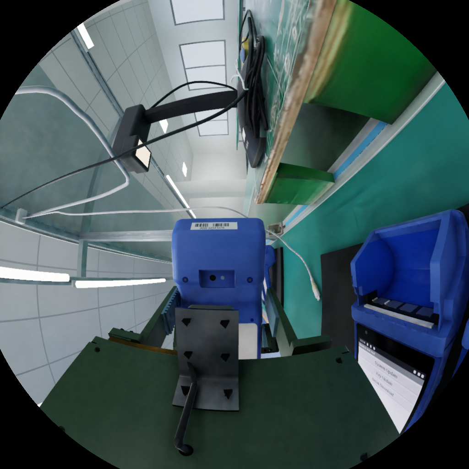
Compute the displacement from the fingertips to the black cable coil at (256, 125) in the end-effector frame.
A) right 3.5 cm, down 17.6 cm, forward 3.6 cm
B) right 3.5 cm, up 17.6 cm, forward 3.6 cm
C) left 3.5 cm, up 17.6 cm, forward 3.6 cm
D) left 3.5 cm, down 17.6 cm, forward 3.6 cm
B
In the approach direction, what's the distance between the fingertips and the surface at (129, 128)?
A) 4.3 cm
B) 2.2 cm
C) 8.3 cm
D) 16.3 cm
C
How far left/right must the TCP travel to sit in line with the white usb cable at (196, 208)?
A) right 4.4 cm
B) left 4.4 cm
B
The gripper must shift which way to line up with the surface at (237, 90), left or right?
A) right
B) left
A
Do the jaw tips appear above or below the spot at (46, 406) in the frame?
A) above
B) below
A
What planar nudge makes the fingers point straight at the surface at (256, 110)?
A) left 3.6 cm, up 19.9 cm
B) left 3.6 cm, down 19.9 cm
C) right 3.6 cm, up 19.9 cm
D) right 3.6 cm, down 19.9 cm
C
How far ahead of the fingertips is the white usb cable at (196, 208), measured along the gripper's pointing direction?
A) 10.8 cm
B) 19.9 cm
A
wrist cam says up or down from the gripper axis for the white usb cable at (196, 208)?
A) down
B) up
B
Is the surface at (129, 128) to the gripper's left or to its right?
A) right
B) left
B
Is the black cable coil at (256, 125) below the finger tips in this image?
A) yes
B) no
B
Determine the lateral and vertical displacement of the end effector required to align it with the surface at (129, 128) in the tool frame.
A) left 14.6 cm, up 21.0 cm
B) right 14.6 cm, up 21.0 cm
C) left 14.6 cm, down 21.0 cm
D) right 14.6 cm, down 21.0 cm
A
